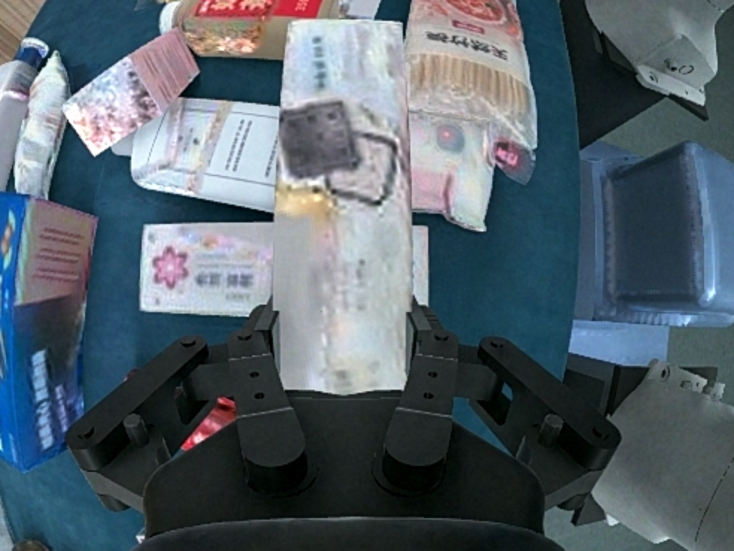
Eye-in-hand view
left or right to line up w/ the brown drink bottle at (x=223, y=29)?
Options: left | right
left
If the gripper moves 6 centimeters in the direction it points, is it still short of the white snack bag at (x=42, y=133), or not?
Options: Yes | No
Yes
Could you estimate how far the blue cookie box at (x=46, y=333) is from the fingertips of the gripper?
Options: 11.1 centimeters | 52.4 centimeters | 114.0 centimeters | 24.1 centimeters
24.1 centimeters
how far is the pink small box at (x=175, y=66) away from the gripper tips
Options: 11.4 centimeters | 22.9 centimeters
22.9 centimeters
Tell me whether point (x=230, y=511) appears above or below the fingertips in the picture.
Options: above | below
below
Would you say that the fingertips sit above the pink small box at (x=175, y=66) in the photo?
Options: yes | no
no
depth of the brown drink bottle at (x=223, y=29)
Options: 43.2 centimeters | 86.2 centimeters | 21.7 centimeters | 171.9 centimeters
21.7 centimeters
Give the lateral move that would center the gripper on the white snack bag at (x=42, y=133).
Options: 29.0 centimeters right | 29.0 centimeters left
29.0 centimeters left
